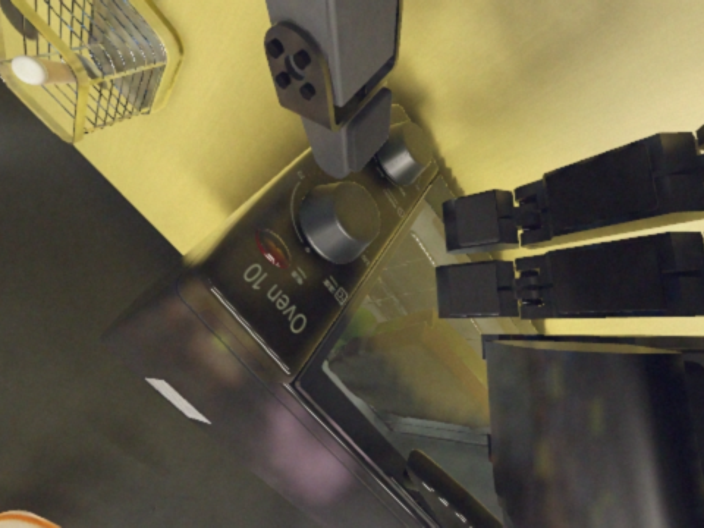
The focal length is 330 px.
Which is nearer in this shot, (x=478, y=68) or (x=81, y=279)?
(x=478, y=68)

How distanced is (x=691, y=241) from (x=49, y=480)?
61.3 centimetres

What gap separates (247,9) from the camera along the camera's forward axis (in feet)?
0.820

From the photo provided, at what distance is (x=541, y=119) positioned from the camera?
0.210 metres

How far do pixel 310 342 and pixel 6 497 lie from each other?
19.94 inches

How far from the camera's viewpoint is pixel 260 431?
0.188m

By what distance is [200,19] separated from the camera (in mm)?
272

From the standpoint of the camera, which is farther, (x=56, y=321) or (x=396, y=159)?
(x=56, y=321)

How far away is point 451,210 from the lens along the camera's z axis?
14.5 centimetres

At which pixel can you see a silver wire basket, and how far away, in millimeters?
[150, 59], 310 millimeters

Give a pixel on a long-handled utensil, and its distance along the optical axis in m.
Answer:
(44,75), 0.187 m

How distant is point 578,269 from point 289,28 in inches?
4.39

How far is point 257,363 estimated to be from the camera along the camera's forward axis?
0.405 feet

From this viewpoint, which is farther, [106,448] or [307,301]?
[106,448]

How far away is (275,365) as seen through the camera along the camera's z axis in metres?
0.117

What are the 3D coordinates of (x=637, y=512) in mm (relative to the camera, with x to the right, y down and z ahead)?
(24, 21, 28)

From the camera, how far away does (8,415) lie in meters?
0.386

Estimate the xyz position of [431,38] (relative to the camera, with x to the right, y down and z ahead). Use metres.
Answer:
(0.050, -0.141, 0.209)

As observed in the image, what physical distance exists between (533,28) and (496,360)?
0.701 feet
